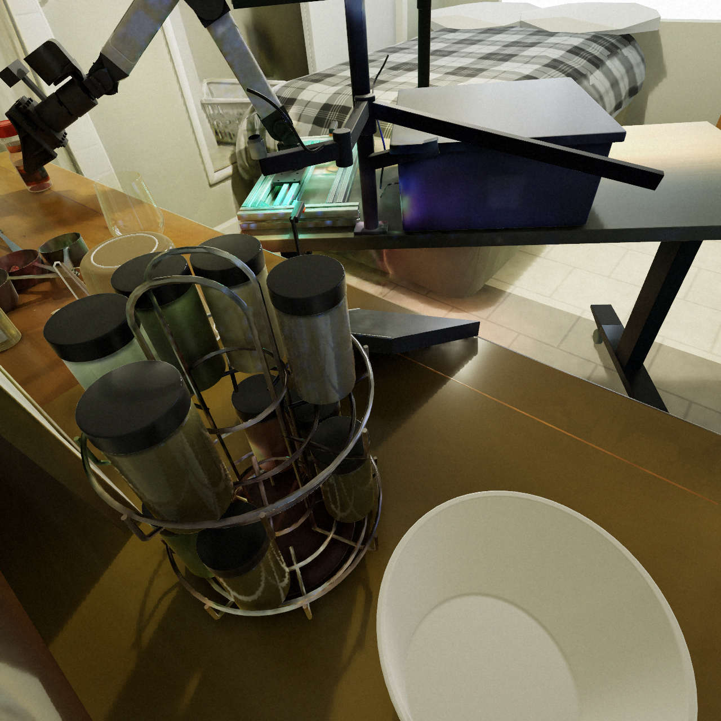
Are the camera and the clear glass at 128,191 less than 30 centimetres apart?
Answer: nope
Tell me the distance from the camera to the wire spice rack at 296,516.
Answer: 38.3 centimetres
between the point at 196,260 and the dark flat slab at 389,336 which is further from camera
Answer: the dark flat slab at 389,336
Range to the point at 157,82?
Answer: 200.1 centimetres
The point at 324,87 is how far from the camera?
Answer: 214.2 centimetres
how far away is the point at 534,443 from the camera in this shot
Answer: 42.9 centimetres
